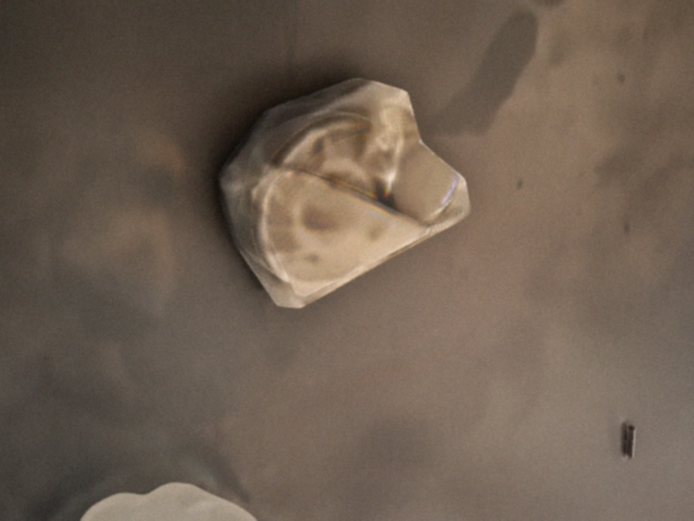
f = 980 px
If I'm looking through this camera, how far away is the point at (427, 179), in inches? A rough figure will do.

10 inches

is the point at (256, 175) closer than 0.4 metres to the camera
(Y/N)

Y

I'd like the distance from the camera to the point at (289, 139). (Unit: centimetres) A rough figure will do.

23 centimetres

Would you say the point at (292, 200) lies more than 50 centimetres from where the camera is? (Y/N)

N

